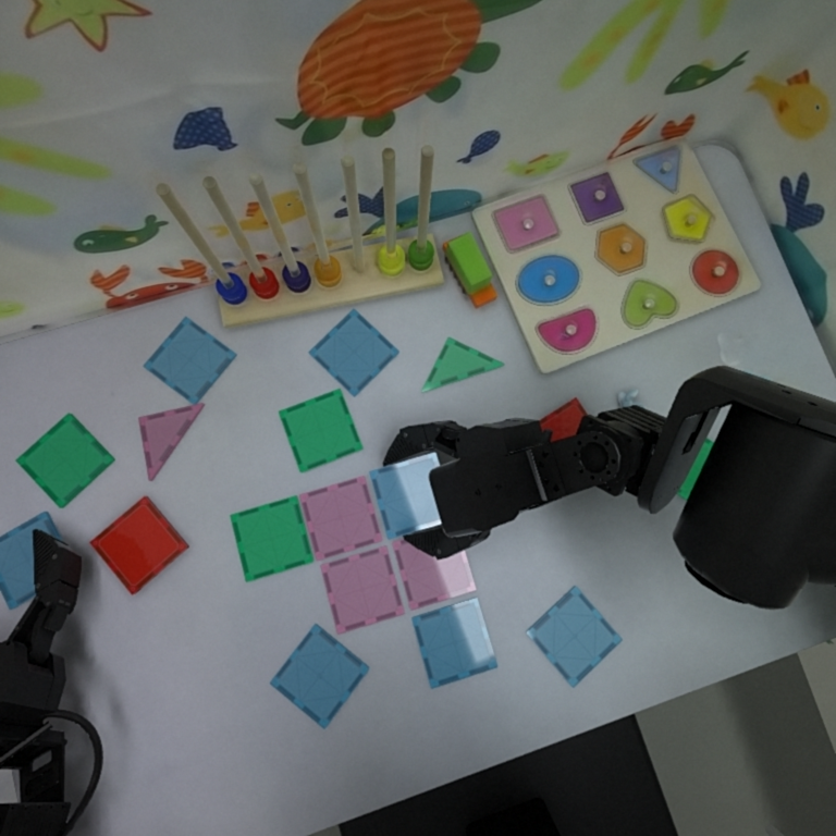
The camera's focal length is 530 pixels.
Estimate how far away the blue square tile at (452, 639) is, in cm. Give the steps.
True span ~ 7.5 cm
Edges: (443, 607), (464, 677)
Apparent span = sqrt((464 - 443)**2 + (677 - 607)**2) = 73 px
Depth = focal length * true span / apparent span = 530 * 7.5 / 73 = 54.5 cm
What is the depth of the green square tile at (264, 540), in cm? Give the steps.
True span ~ 7.6 cm
Edges: (237, 548), (305, 528)
Apparent span = sqrt((305 - 237)**2 + (548 - 528)**2) = 71 px
Depth = focal length * true span / apparent span = 530 * 7.6 / 71 = 56.7 cm
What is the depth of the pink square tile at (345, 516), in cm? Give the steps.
True span ~ 7.5 cm
Edges: (308, 527), (374, 508)
Apparent span = sqrt((374 - 308)**2 + (527 - 508)**2) = 69 px
Depth = focal length * true span / apparent span = 530 * 7.5 / 69 = 57.6 cm
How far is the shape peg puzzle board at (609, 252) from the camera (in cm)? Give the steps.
True span ~ 29.8 cm
Edges: (504, 294), (722, 207)
Apparent span = sqrt((722 - 504)**2 + (294 - 207)**2) = 235 px
Depth = focal length * true span / apparent span = 530 * 29.8 / 235 = 67.2 cm
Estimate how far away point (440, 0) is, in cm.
36.5
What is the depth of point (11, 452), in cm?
59.0
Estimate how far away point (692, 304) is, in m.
0.64
